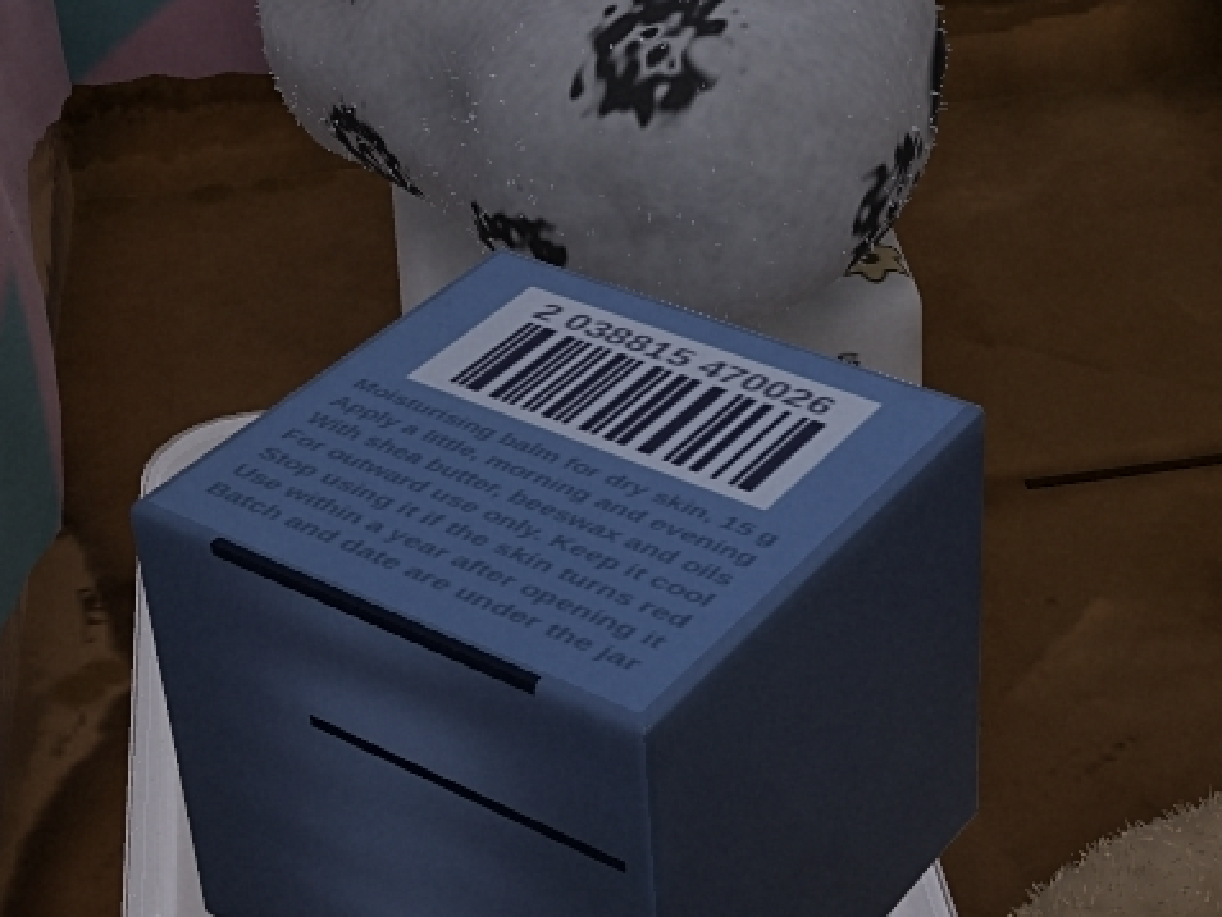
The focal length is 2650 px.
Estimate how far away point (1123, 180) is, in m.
0.28
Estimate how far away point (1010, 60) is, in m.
0.30
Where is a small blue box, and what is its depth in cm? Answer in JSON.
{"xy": [575, 813], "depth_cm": 14.0}
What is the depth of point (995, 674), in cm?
21.6
